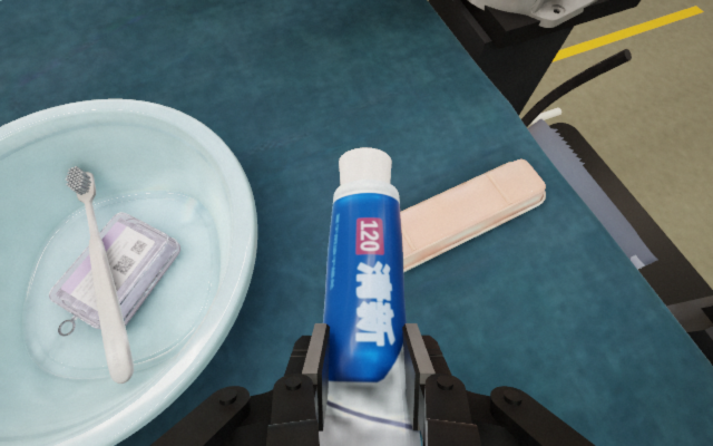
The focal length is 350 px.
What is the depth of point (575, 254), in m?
0.314
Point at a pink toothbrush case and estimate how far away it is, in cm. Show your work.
Position in the image: (455, 224)
Edges: (456, 188), (477, 231)
Size in the image = √((477 − 456)² + (231 − 188)²) = 48 px
Real size ≈ 4.3 cm
Depth = focal length × real size ÷ size in the image = 350 × 4.3 ÷ 48 = 31.4 cm
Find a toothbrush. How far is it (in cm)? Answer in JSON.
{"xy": [85, 187], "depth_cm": 29.6}
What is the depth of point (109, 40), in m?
0.427
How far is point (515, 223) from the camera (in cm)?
32.6
